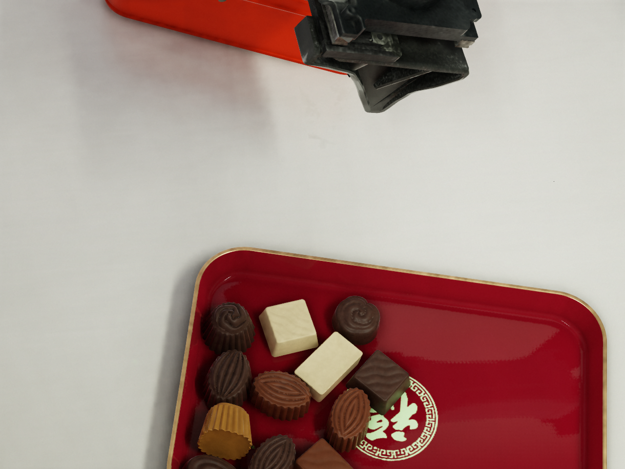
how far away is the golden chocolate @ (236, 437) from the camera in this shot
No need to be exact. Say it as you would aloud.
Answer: Eighty-four centimetres
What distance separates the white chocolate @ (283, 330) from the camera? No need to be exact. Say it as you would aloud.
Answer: Eighty-eight centimetres
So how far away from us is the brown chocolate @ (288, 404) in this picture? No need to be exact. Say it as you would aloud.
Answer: Eighty-five centimetres
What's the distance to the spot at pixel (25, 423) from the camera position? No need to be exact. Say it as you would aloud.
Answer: Eighty-five centimetres
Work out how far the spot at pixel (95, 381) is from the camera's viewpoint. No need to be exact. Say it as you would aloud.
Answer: Eighty-seven centimetres
